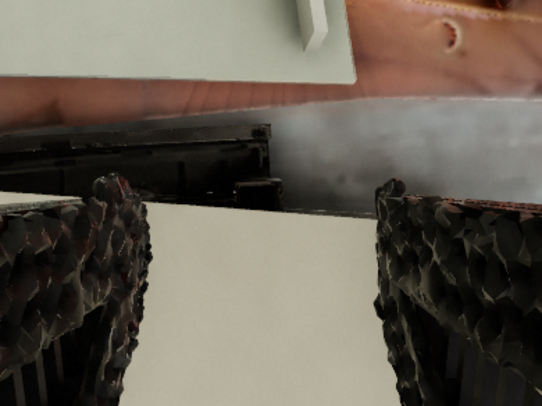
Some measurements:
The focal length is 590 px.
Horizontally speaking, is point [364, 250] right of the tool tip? Yes
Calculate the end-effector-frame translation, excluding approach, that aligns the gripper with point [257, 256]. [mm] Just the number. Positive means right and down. 0, 33
